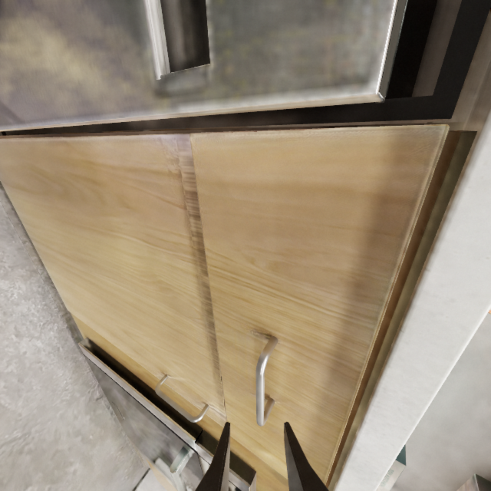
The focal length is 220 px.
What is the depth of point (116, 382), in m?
0.582
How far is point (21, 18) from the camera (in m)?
0.170
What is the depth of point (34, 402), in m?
0.722
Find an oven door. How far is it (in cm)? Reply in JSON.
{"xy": [178, 451], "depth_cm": 53.0}
